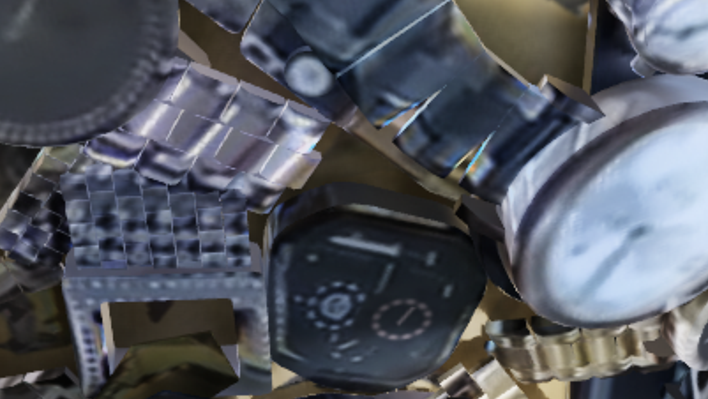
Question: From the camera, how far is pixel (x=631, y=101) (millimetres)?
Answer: Roughly 129 mm from the viewpoint.

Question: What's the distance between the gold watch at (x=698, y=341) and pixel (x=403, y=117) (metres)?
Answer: approx 0.071 m

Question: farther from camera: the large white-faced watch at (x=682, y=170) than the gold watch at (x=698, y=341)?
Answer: No.

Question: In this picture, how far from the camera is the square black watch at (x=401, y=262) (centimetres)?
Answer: About 16.0 cm from the camera.

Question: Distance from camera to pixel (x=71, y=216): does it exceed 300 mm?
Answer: No.

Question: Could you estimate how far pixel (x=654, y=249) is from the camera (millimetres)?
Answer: I'd estimate 145 mm.

